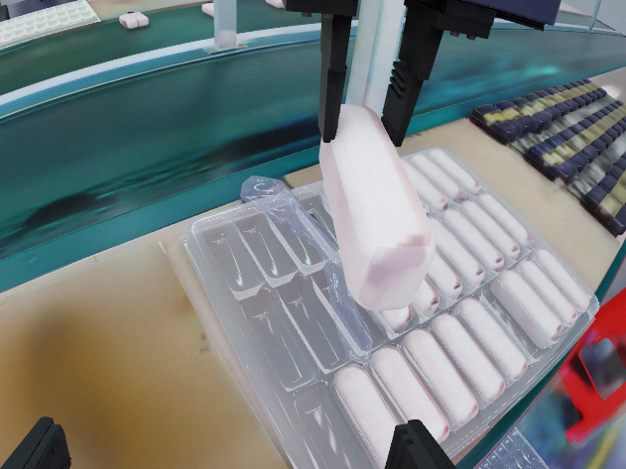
Taking depth into account, point x=323, y=129 and the white rounded block at x=366, y=190 are 4.3 centimeters apart.
The white rounded block at x=366, y=190 is at a depth of 15.2 centimeters.
The distance of point x=510, y=79 from point x=62, y=315 is about 129.0 centimeters.
